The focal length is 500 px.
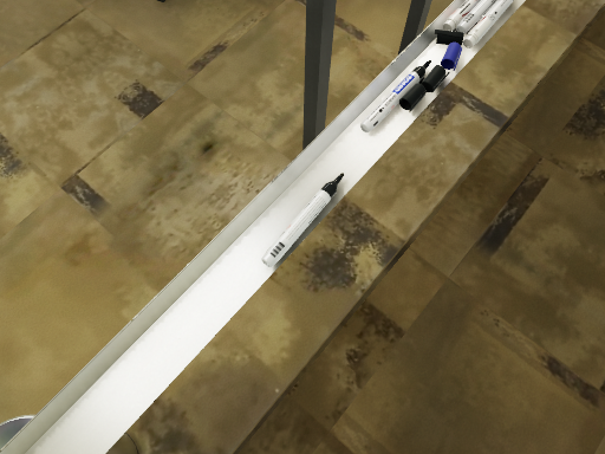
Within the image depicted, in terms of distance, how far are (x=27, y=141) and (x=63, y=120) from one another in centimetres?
12.2

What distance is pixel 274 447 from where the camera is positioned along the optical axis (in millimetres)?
1181

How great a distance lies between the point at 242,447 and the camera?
46.48 inches

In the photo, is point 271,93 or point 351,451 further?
point 271,93

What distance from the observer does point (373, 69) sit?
164.3 centimetres

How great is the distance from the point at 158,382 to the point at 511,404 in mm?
1047

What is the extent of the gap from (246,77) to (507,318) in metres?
1.070

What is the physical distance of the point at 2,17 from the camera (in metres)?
1.729

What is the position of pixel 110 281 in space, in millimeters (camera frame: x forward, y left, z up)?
(1345, 516, -148)

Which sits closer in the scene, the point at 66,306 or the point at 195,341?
the point at 195,341

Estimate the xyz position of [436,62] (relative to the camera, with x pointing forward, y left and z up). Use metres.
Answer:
(0.603, -0.162, 0.199)

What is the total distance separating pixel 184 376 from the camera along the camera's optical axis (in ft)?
4.087

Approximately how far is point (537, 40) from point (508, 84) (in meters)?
0.225

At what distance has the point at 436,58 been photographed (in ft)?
1.987

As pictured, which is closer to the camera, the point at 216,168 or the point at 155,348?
the point at 155,348

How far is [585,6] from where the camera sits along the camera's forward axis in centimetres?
176.1

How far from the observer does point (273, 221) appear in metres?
0.516
